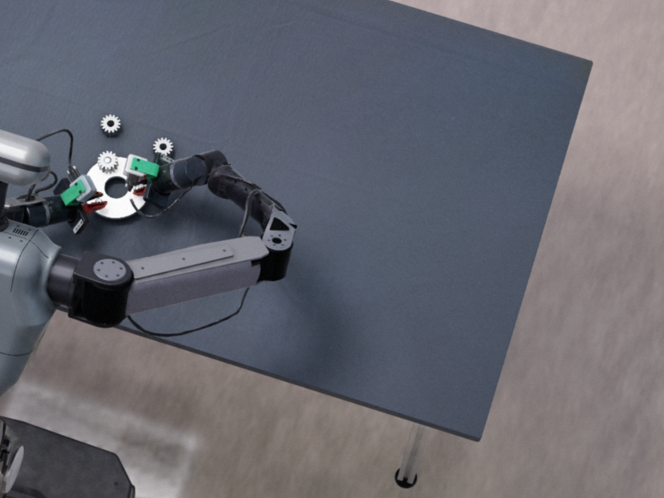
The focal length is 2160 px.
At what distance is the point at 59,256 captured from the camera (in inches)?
155.45

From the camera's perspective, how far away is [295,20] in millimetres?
4675

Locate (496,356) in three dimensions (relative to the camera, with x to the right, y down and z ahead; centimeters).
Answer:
(33.8, 22.0, 442.7)

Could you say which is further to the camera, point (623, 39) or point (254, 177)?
point (623, 39)

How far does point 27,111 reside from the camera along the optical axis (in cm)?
457.0

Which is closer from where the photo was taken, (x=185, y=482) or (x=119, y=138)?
(x=119, y=138)

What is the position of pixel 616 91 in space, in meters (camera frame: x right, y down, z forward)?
(0.747, -0.412, 5.643)

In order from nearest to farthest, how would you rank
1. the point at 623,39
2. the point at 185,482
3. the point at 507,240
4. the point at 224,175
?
the point at 224,175 → the point at 507,240 → the point at 185,482 → the point at 623,39

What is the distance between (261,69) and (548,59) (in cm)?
62.3

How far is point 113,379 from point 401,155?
3.695 ft

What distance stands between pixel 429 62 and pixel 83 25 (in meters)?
0.75

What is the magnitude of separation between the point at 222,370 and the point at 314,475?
0.35m

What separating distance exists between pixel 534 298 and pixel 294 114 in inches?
43.33

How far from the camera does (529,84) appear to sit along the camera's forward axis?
4648mm

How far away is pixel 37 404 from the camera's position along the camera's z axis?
207.54 inches

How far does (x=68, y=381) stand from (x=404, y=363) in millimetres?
1193

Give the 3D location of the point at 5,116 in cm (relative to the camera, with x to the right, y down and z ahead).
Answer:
(-69.0, -27.9, 456.3)

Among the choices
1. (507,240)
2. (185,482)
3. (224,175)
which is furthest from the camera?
(185,482)

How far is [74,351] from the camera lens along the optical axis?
532.4 cm

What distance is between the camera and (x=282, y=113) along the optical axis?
180.95 inches

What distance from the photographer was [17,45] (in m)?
4.62

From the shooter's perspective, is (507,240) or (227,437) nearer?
(507,240)

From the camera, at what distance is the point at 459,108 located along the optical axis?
4619mm
